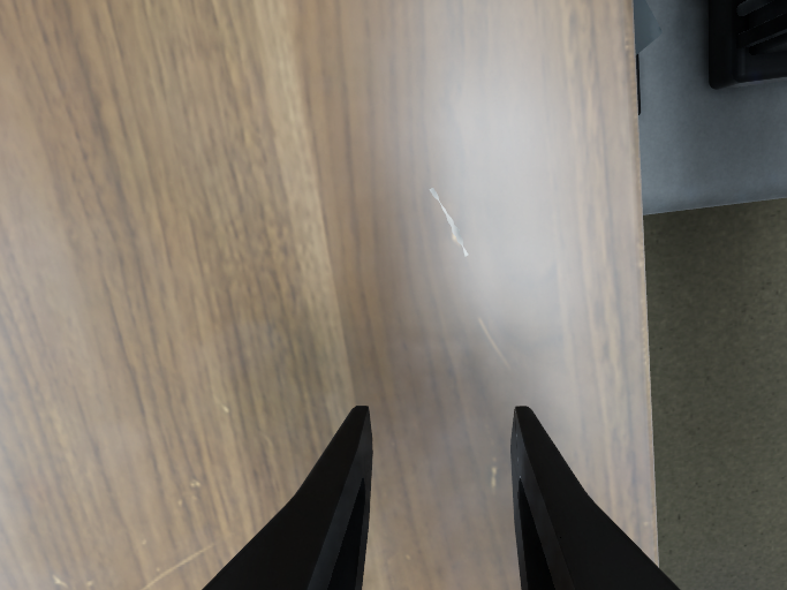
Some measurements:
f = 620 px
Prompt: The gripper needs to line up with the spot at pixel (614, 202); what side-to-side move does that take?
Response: 5.8cm to the right.

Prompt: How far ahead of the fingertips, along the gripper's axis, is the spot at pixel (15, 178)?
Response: 10.1cm.

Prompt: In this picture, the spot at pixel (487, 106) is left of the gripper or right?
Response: Right.

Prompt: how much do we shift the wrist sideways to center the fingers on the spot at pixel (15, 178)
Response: 14.3cm to the left.

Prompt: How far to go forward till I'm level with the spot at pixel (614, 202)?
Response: 9.7cm.

